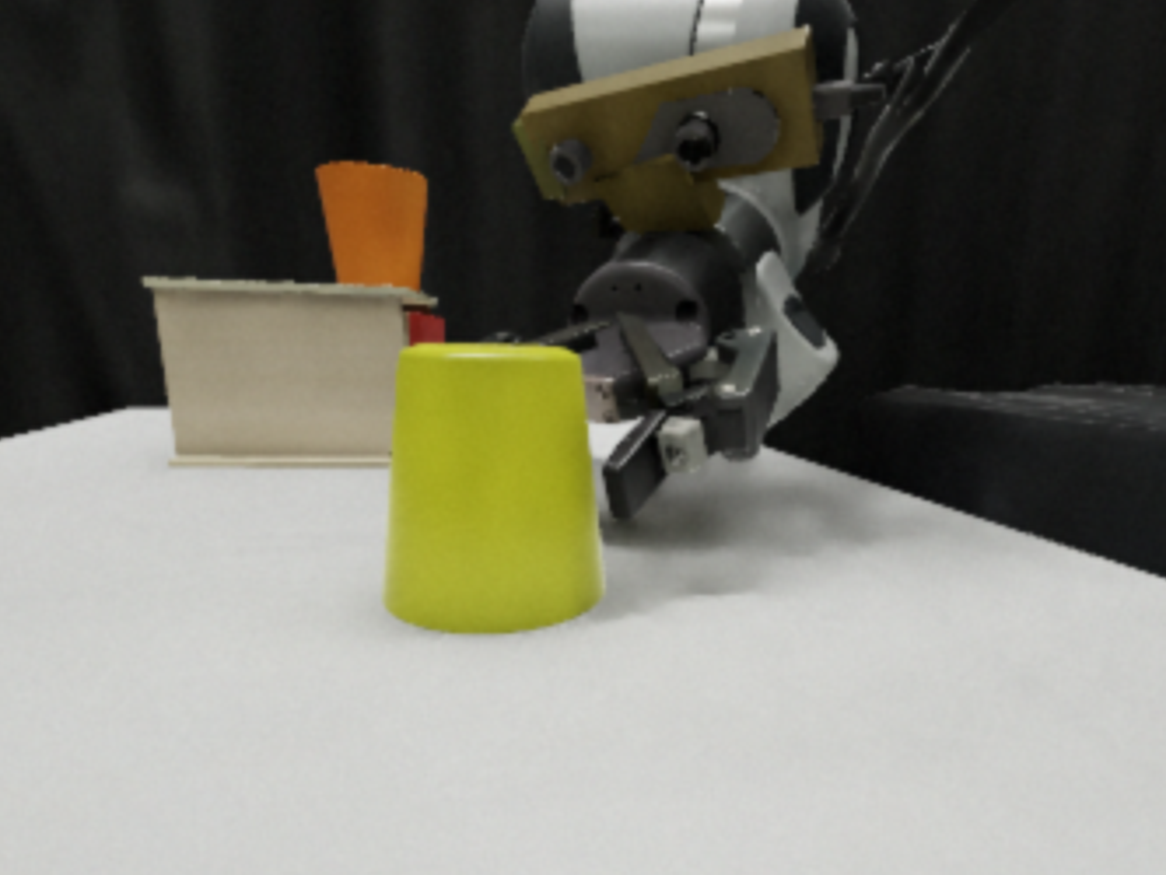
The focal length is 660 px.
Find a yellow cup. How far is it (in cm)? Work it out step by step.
Pixel: (488, 544)
Edge pixels: (493, 343), (493, 632)
Size in the image = 632 - 343 = 289 px
Physical size ≈ 8.5 cm
Distance = focal length * physical size / size in the image = 660 * 8.5 / 289 = 19.4 cm
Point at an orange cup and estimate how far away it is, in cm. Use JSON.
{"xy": [379, 222], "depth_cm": 46.9}
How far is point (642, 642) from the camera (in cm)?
19.8
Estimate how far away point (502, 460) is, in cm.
19.2
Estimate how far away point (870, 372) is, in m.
1.193
